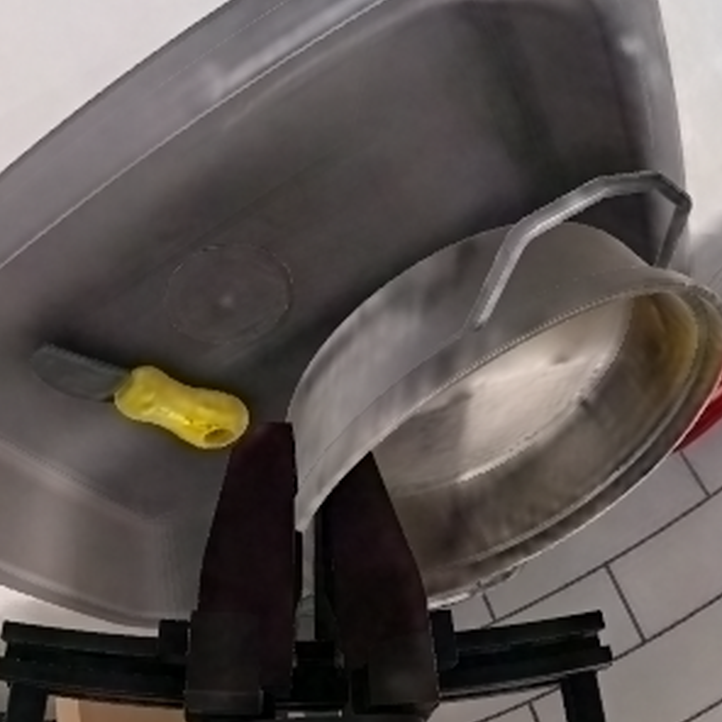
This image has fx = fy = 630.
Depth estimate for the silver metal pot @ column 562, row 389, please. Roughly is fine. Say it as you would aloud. fifteen centimetres
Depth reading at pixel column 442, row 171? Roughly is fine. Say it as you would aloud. sixteen centimetres
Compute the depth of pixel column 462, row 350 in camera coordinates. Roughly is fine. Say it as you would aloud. eight centimetres
